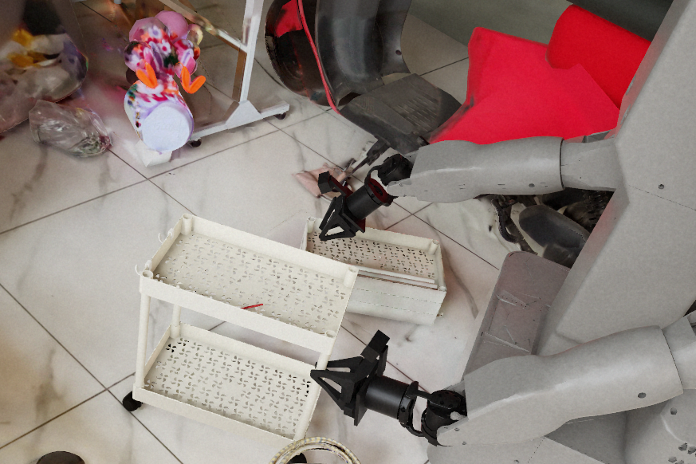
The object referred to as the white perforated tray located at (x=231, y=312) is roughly 0.3 metres long.
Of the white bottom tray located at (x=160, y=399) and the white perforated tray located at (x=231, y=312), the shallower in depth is the white perforated tray.
